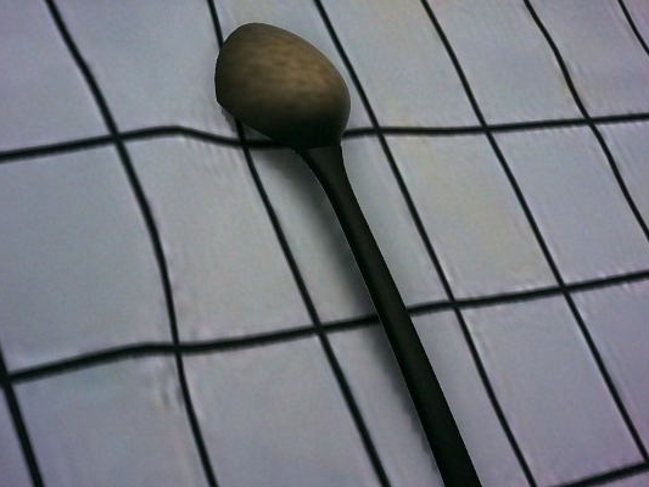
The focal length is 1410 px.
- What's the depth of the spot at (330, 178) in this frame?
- It's roughly 31.7 cm from the lens.
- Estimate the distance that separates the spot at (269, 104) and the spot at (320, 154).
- approx 1.6 cm
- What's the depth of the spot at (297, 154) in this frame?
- Estimated at 31.9 cm.
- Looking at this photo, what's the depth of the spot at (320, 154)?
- About 31.9 cm from the camera.
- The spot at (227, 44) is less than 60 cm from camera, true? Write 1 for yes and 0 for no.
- 1
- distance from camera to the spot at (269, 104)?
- It's 31.7 cm away.
